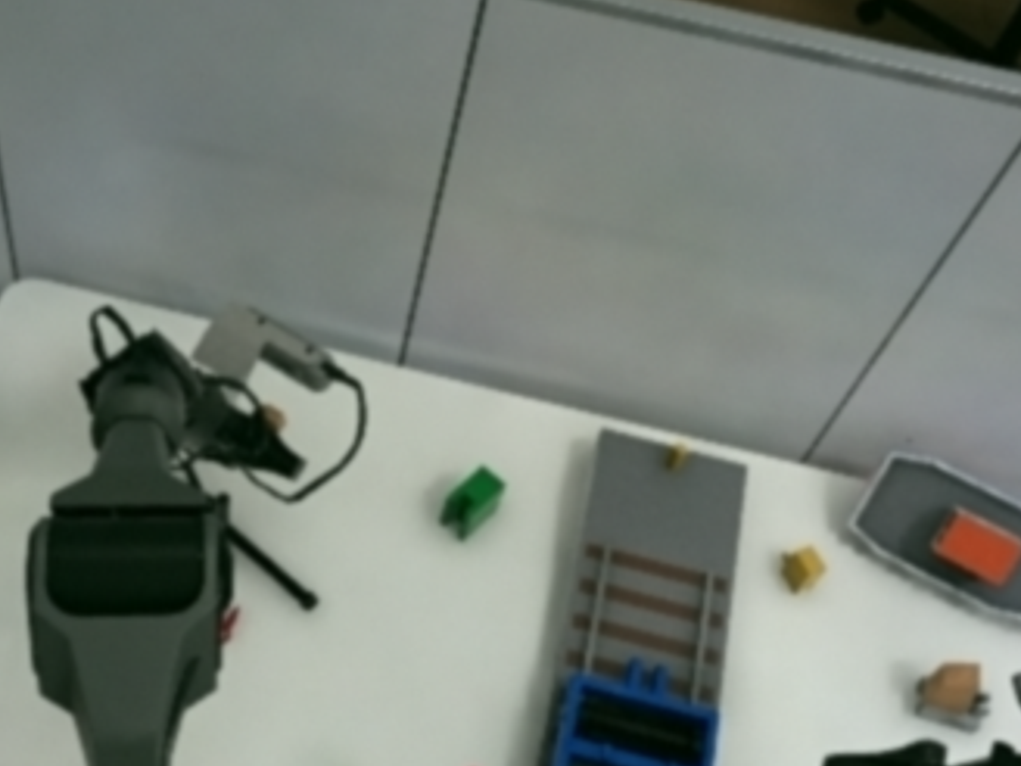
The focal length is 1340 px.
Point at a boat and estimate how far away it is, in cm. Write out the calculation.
Position in the image: (982, 524)
Endpoints: (968, 597), (1017, 498)
Apparent size = sqrt((1017 - 968)**2 + (597 - 498)**2) = 110 px
True size ~ 9.8 cm
Depth = focal length * true size / apparent size = 1340 * 9.8 / 110 = 119.4 cm
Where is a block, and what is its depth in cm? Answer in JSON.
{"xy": [938, 705], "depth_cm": 112.5}
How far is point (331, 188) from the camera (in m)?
1.145
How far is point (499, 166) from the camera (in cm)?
108.7
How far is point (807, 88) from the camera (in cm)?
96.8
